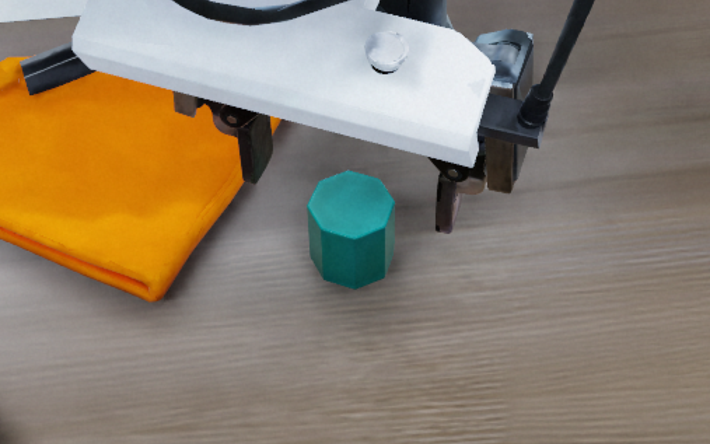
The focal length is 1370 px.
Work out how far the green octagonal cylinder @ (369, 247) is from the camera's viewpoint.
62.5 cm

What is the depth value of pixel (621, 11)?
75.8 cm

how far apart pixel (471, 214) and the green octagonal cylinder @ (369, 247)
7.2 cm

